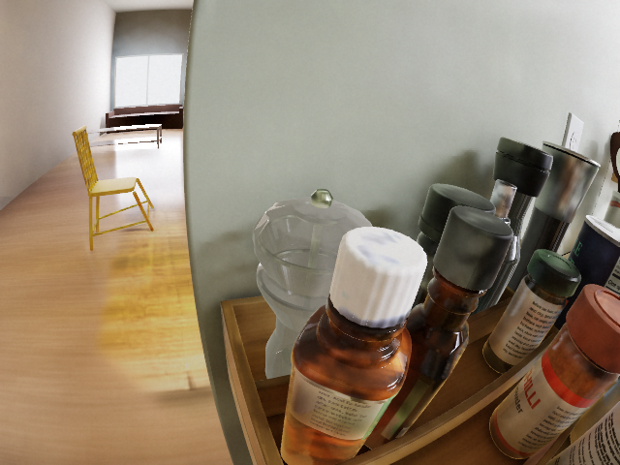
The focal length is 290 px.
Q1. Farther one, the amber bottle at (325,417) or the herb jar at (512,341)?
A. the amber bottle
B. the herb jar
A1. B

Q2. How far away from the viewer does point (336,185) sit?
A. 12.1 centimeters
B. 29.4 centimeters
C. 7.8 centimeters
D. 18.9 centimeters
A2. D

Q3. What's the depth of point (91,345) in this frame?
A. 108.3 centimeters
B. 203.6 centimeters
A3. A

Q4. Need depth of point (482,2) from the camera.
A. 15.4 centimeters
B. 2.4 centimeters
C. 8.3 centimeters
D. 4.4 centimeters
A4. A

Q5. From the camera's point of view, how much farther is point (187,325) than point (609,93)?
A. 105.4 centimeters
B. 48.3 centimeters
A5. A

Q6. How far off is point (300,455) from whoever took this picture?
A. 6.0 centimeters
B. 11.7 centimeters
A6. B

Q7. what is distance of point (364,231) to the camera
A. 6.1 centimeters
B. 8.8 centimeters
C. 18.2 centimeters
D. 12.6 centimeters
A7. B

